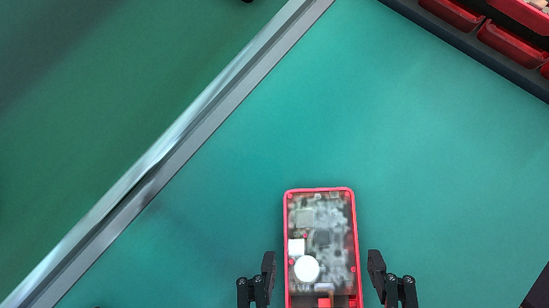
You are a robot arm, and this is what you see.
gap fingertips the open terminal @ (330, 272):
3cm
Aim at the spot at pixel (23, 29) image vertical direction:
up
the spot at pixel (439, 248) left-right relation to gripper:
right
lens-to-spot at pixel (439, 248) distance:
20cm
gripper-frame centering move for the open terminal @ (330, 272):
right by 1cm / down by 2cm
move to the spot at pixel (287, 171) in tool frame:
left by 3cm / up by 5cm / forward by 7cm
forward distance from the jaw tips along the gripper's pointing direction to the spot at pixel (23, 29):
16cm
